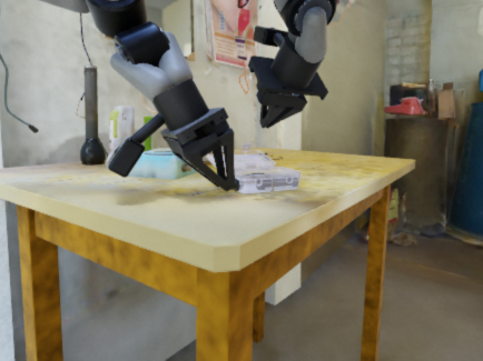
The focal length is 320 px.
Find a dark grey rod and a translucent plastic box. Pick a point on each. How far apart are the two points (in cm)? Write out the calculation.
Dark grey rod: at (90, 157), depth ≈ 67.1 cm
Translucent plastic box: at (258, 179), depth ≈ 44.1 cm
Difference across the image ≈ 35.1 cm
Depth difference = 67.1 − 44.1 = 23.0 cm
Total distance = √(difference across the image² + depth difference²) = √(35.1² + 23.0²) = 42.0 cm
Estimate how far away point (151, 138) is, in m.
0.765
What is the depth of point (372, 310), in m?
1.002
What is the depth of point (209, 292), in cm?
33.2
